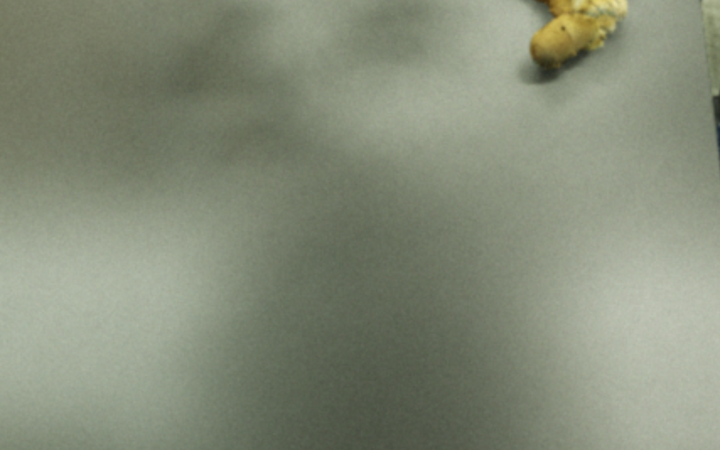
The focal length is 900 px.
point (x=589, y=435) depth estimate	29 inches
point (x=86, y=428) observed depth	31 inches
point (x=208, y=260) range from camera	34 inches
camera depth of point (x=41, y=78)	40 inches
